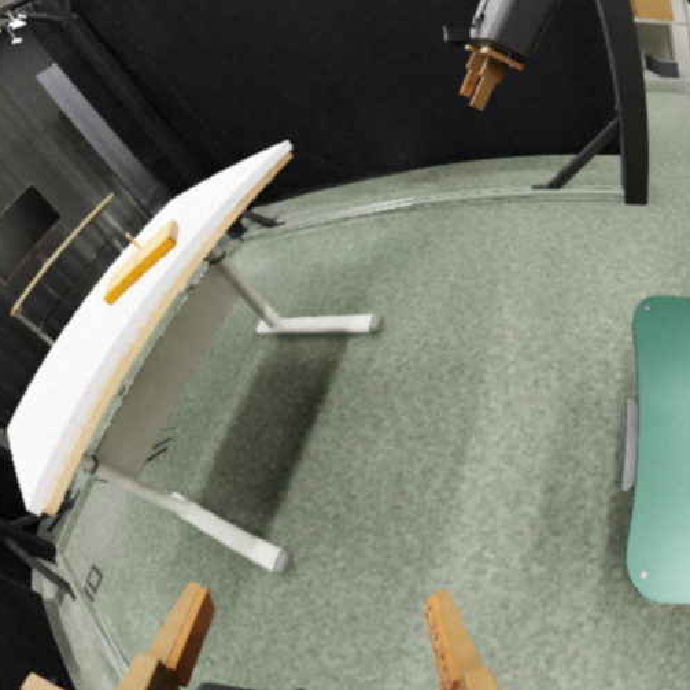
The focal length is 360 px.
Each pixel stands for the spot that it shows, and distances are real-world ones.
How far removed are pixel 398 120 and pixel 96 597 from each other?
2238mm

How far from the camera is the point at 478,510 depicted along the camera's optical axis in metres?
0.625

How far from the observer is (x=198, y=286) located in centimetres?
99.5

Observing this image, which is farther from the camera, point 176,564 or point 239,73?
point 239,73

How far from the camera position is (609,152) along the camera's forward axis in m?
0.940

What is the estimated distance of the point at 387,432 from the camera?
0.837 metres

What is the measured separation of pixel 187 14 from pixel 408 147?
1.181 metres

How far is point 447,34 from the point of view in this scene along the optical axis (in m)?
0.254

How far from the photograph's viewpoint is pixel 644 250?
0.772 meters

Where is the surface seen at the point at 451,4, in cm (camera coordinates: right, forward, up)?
(34.6, 74.3, 111.3)

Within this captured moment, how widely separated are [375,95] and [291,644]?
5.812 ft

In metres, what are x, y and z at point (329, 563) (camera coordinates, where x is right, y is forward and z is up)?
(-0.033, 0.686, -0.483)

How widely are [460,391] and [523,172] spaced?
42.03 inches

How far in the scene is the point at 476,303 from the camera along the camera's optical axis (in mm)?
954

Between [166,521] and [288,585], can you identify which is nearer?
[288,585]

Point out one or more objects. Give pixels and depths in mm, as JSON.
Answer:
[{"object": "white rectangular slab", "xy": [76, 365], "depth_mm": 457}]

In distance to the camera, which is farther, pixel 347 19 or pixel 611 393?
pixel 347 19

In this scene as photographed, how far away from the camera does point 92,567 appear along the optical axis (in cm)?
97.4
